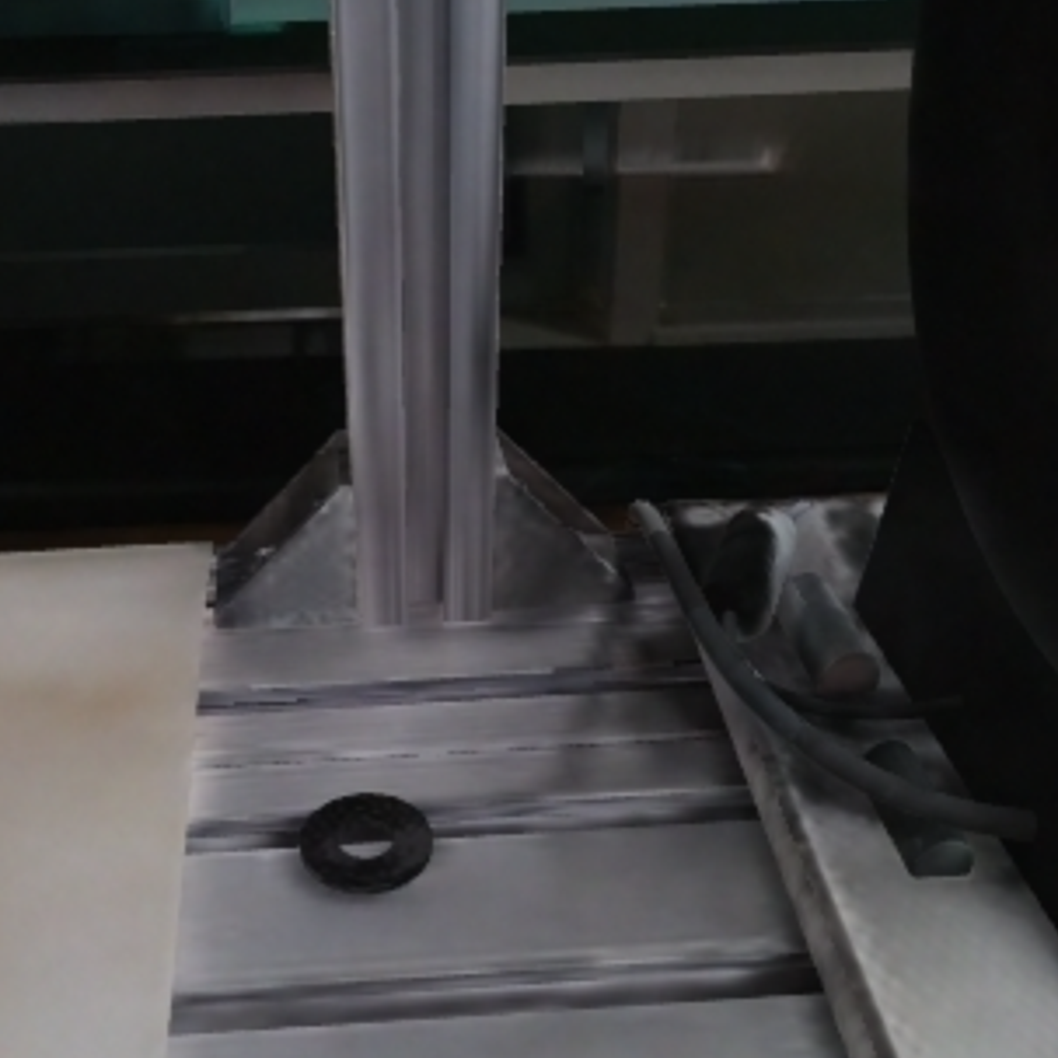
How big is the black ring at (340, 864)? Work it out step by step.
Physical size: about 2.4 cm
Opposite edges: (301, 843), (432, 843)
Size in the image = 432 - 301 = 131 px
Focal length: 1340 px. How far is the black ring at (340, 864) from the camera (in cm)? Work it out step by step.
Depth = focal length * physical size / size in the image = 1340 * 2.4 / 131 = 24.5 cm
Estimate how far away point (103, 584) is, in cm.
31.4
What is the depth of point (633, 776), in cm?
25.7
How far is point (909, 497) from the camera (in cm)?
26.6
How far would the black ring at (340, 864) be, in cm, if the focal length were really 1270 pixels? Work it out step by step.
Depth = focal length * physical size / size in the image = 1270 * 2.4 / 131 = 23.3 cm
